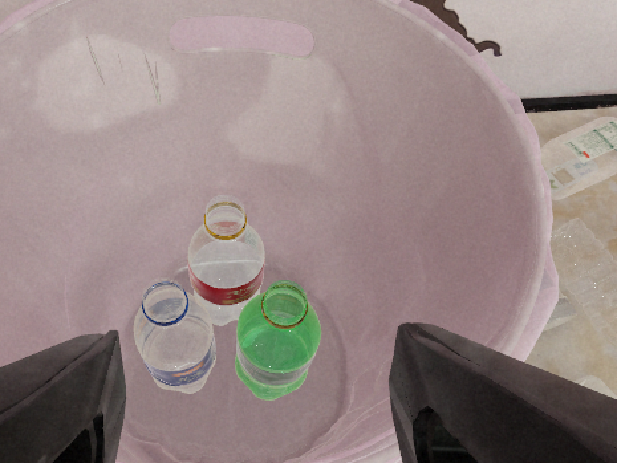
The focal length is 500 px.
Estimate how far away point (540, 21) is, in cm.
58.1
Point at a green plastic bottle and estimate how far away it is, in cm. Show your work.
Position in the image: (272, 370)
Edges: (236, 338), (319, 342)
Size in the image = √((319 − 236)² + (342 − 338)²) = 83 px
Physical size ≈ 5.8 cm
Distance from the camera = focal length × physical size / size in the image = 500 × 5.8 / 83 = 34.9 cm
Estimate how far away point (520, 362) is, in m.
0.055
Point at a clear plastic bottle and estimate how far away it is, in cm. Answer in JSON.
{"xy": [177, 324], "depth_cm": 32.1}
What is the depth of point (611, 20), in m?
0.595
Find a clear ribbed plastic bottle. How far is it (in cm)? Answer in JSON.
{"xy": [576, 268], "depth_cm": 47.6}
